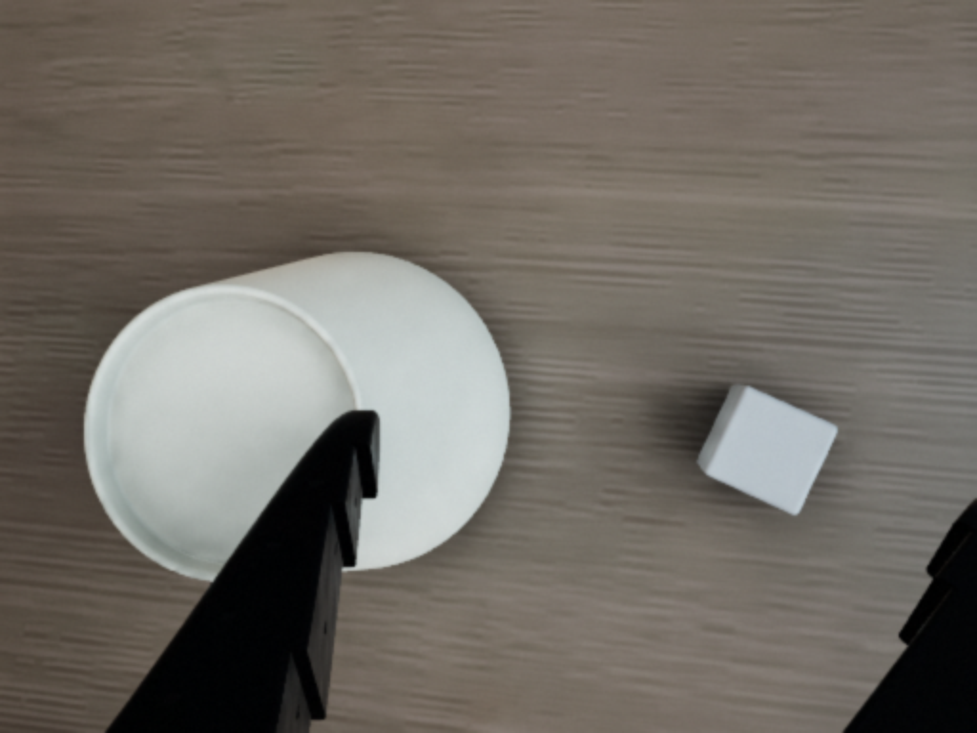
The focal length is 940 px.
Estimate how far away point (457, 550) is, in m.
0.212
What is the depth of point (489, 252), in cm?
21.1
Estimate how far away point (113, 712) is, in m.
0.224
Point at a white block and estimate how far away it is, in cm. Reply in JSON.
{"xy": [745, 438], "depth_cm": 18.2}
